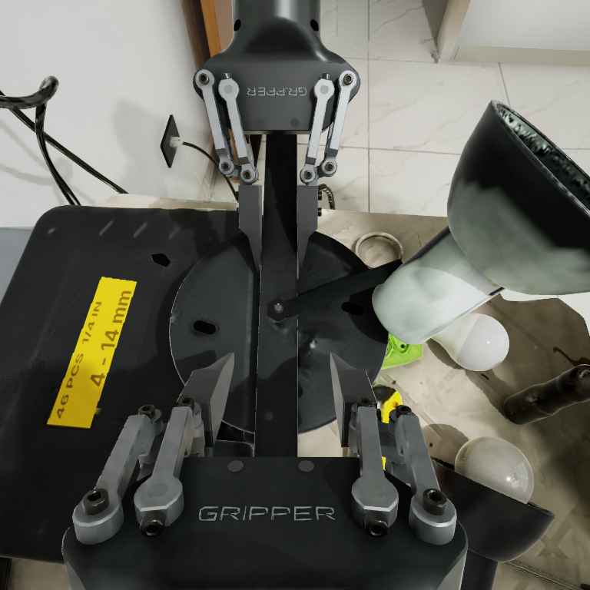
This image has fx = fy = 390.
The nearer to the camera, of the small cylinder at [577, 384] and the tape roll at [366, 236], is the small cylinder.
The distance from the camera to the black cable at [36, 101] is 361 millimetres.
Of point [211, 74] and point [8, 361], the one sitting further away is point [8, 361].
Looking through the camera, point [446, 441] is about 381 millimetres away.
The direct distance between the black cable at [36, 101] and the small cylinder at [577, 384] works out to 522 millimetres.
